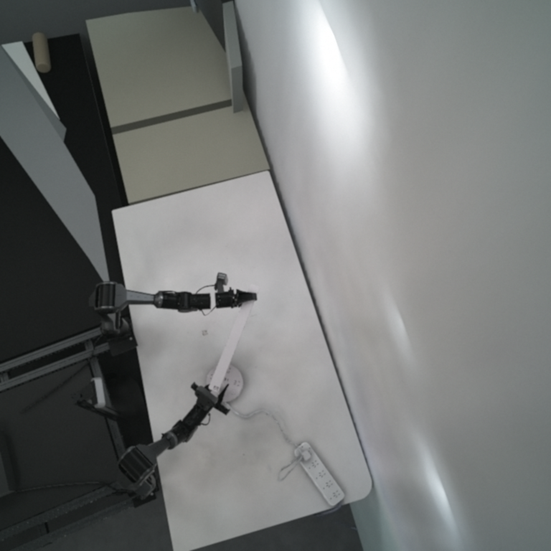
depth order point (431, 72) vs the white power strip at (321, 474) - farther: the white power strip at (321, 474)
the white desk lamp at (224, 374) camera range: 1.76 metres
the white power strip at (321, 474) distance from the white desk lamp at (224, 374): 0.55 metres
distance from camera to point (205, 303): 1.82 metres
